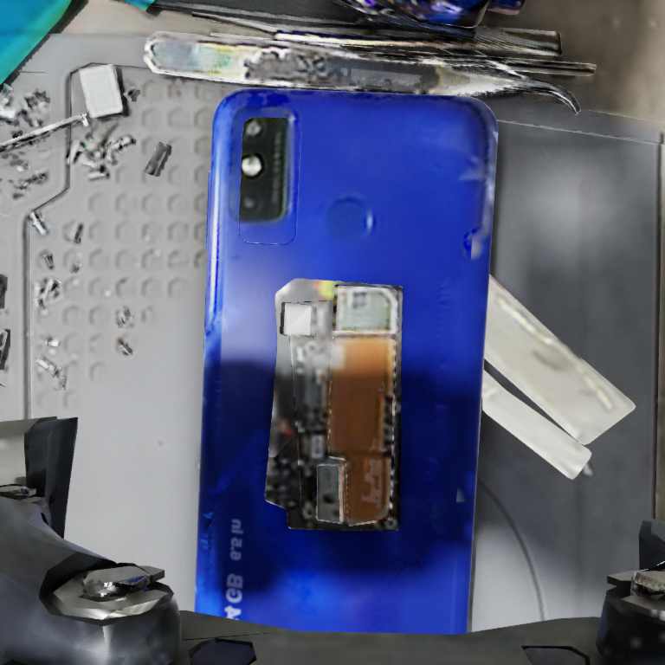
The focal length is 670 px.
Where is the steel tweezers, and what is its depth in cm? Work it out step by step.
Location: (372, 77)
Edge pixels: (144, 50), (566, 89)
Size in pixels = √((566 - 144)² + (89 - 50)²) = 424 px
True size ≈ 11.7 cm
Depth = focal length × true size / size in pixels = 670 × 11.7 / 424 = 18.5 cm
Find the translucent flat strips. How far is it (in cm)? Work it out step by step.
Location: (510, 335)
Edge pixels: (493, 419), (562, 342)
Size in pixels = √((562 - 493)² + (419 - 342)²) = 103 px
True size ≈ 2.9 cm
Depth = focal length × true size / size in pixels = 670 × 2.9 / 103 = 18.9 cm
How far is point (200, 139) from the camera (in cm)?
19.2
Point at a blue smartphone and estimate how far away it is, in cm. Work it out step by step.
Location: (293, 151)
Edge pixels: (203, 356), (483, 367)
Size in pixels = √((483 - 203)² + (367 - 356)²) = 280 px
True size ≈ 7.5 cm
Depth = focal length × true size / size in pixels = 670 × 7.5 / 280 = 17.9 cm
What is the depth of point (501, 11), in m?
0.191
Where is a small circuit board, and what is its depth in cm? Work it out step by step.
Location: (307, 478)
Edge pixels: (331, 529), (337, 281)
Size in pixels = √((337 - 331)² + (529 - 281)²) = 248 px
True size ≈ 6.6 cm
Depth = focal length × true size / size in pixels = 670 × 6.6 / 248 = 17.8 cm
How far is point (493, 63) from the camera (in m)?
0.183
